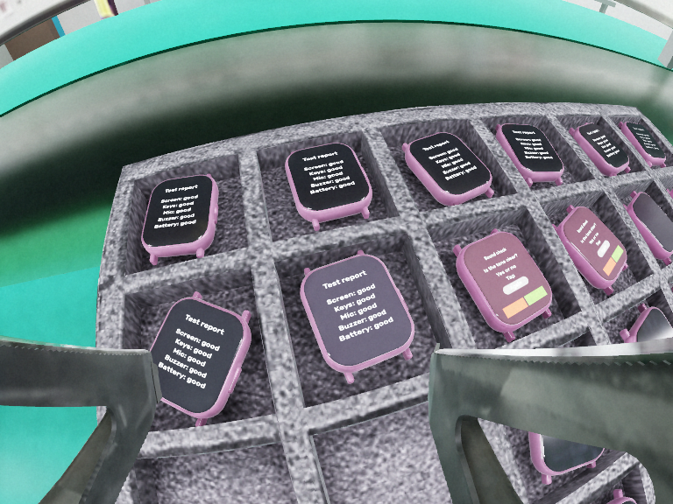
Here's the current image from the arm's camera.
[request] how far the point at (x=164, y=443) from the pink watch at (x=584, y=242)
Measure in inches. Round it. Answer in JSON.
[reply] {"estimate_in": 8}
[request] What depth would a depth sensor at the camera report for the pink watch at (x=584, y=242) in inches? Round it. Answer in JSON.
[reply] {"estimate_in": 6}
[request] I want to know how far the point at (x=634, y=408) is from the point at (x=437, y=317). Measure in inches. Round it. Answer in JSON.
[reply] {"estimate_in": 5}
